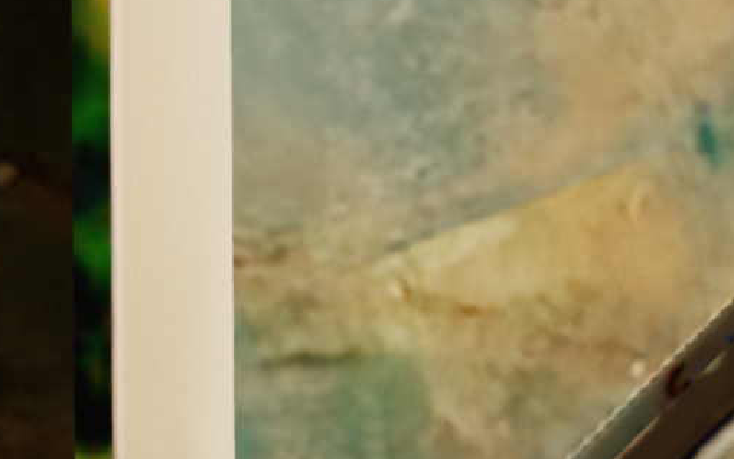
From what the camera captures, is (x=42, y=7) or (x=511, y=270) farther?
(x=511, y=270)

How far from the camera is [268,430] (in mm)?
411

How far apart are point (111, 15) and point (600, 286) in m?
0.382

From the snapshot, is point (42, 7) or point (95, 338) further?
point (42, 7)

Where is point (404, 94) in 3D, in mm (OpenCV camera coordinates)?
(15, -55, 418)

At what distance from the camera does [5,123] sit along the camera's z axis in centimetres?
38.5

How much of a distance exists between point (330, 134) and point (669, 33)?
0.154m

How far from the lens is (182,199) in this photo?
0.109 m

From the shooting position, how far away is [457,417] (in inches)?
16.86

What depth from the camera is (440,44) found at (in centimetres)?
42.1

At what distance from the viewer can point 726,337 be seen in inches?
17.82

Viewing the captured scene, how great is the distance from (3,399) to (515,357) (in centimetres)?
20.9

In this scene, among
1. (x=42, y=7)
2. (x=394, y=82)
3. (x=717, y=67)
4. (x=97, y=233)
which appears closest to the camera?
(x=97, y=233)

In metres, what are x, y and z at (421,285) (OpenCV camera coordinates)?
(0.023, 0.023, 0.423)

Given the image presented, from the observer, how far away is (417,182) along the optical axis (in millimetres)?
421

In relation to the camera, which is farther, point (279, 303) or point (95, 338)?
point (279, 303)

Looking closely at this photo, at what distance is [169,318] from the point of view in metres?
0.102

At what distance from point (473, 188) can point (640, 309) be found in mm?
91

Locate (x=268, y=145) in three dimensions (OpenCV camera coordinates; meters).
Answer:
(-0.040, -0.034, 0.407)

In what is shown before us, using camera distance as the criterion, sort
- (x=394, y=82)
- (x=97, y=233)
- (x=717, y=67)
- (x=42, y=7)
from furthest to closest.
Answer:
(x=717, y=67), (x=394, y=82), (x=42, y=7), (x=97, y=233)

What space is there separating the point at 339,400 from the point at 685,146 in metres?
0.184

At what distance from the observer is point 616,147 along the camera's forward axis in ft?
1.440

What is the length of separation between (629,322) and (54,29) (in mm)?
267
